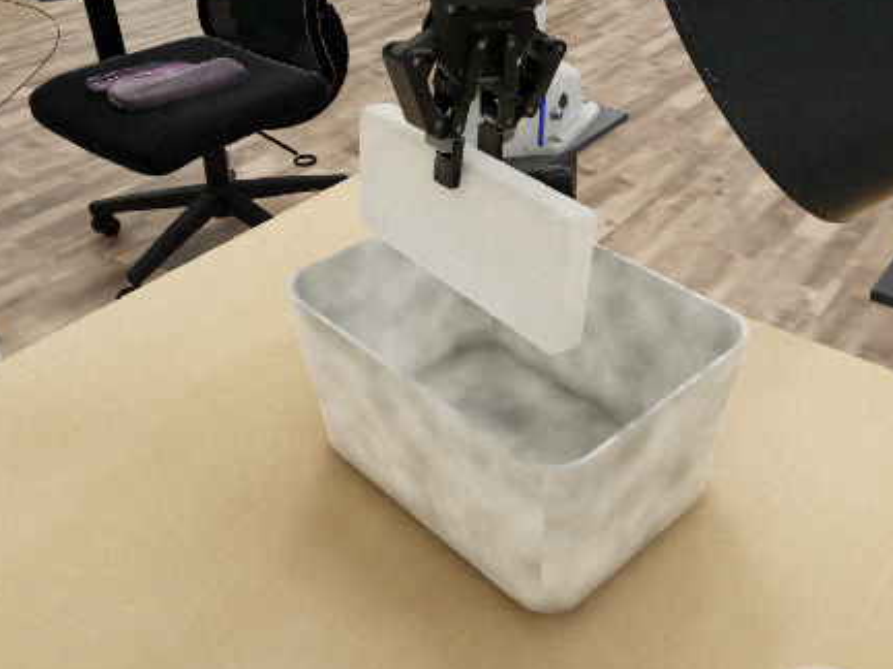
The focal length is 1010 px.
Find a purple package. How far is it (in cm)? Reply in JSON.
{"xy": [141, 91], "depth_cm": 217.0}
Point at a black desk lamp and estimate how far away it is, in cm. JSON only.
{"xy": [827, 62], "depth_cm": 33.9}
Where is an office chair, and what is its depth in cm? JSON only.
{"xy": [282, 48], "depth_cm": 248.0}
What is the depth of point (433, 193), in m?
0.704
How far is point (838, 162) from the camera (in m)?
0.349
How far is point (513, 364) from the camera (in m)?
0.917
